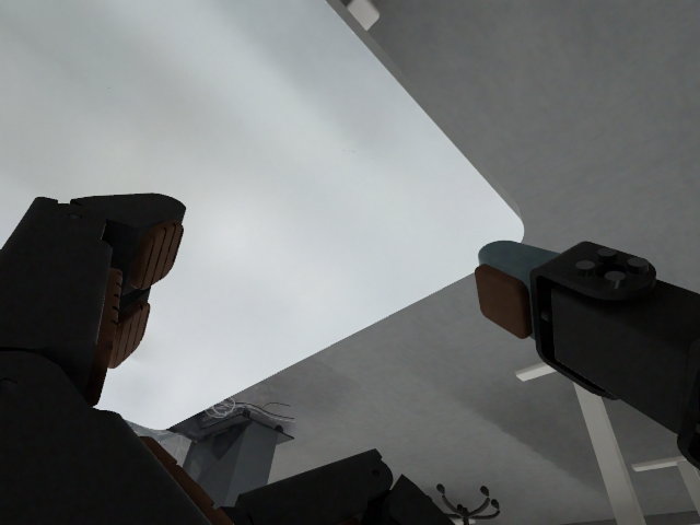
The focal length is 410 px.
[request] How far apart are the surface at (520, 174) and the surface at (404, 228) in real space, point to point (inches)?
[reply] Approx. 36.4 inches.
[request] Determine whether the surface at (91, 35) is positioned at a distance of less than 5.1 inches from the camera. True or false?
[reply] False.
[request] Please identify which of the surface at (202, 242) and the surface at (242, 510) is nearest the camera.
[reply] The surface at (242, 510).
[request] Which object lies further away from the lens, the surface at (520, 174) or the surface at (404, 228)?
[reply] The surface at (520, 174).
[request] Is the surface at (361, 101) nearer the camera than the surface at (370, 190) is? True or false?
[reply] True.
